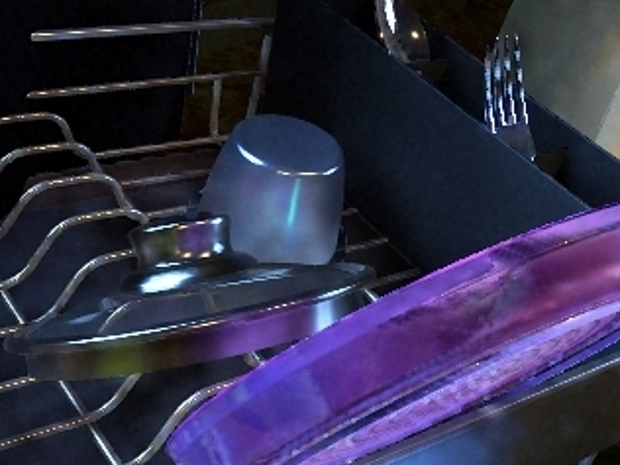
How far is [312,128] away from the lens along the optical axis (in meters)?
0.56

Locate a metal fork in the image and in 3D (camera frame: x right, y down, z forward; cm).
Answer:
(520, 130), at (10.6, -5.2, 51.5)

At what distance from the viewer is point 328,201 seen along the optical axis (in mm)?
532

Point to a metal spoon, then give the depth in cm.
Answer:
[389,4], 57.1 cm

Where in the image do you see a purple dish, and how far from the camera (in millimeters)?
(403,346), 255 millimeters

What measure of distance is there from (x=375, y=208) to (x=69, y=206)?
0.18 m

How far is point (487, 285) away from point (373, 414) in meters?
0.04

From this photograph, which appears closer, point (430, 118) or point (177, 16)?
point (430, 118)

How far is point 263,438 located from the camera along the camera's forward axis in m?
0.27

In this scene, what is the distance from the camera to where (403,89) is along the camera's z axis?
54.7 cm

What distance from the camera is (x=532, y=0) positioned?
724 mm

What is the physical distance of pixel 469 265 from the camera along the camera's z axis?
253 mm

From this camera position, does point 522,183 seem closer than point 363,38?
Yes

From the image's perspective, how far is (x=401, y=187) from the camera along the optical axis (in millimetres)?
569

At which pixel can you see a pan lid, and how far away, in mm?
[256, 307], 366 mm

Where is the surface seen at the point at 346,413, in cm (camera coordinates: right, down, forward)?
(0.9, 4.6, 26.4)

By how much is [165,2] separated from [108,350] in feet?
0.98

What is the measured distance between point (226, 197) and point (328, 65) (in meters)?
0.12

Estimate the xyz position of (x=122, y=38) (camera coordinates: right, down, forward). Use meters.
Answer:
(-0.107, -0.111, 0.592)

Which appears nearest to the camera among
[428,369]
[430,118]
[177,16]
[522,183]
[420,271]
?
[428,369]

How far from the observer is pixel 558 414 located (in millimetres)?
426
